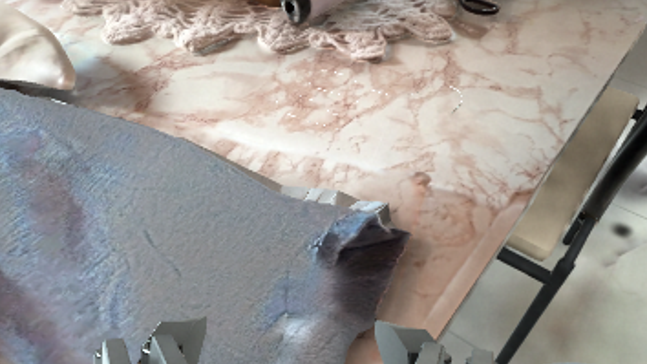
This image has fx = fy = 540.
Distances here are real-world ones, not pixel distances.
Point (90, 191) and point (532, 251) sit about twenty-six inches from each other.
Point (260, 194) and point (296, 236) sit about two inches from each other.
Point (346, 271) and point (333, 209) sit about two inches from each other.
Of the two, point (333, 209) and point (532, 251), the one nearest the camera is point (333, 209).
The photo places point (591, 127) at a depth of forty inches.
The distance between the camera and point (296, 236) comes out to fourteen inches.
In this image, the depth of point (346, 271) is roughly thirteen inches.
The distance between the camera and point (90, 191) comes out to fifteen inches.
